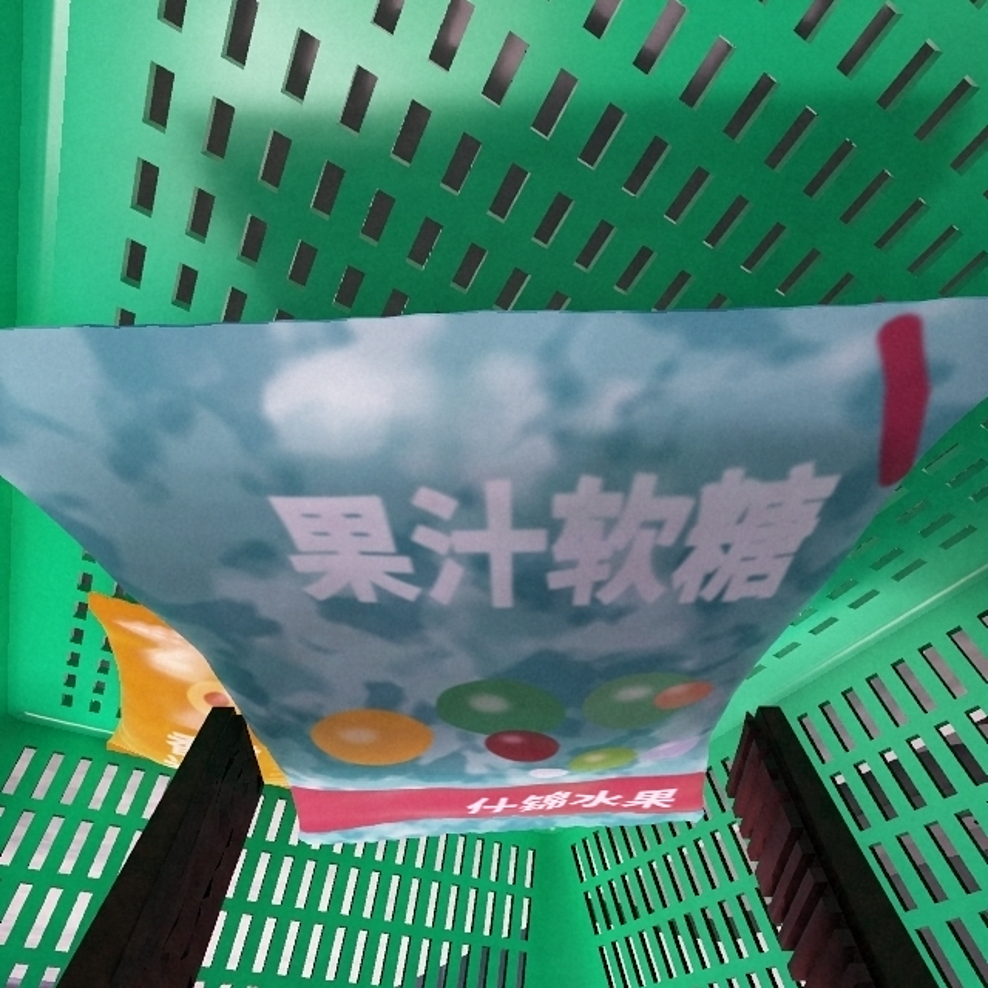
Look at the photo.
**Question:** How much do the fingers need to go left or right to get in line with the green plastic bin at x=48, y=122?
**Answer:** Close to 5.5 centimetres left.

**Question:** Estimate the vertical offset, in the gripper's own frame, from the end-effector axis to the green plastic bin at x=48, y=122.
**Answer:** Move the gripper 10.3 centimetres up.

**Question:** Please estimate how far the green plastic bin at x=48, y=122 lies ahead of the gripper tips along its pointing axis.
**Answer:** Around 1.2 centimetres to go.

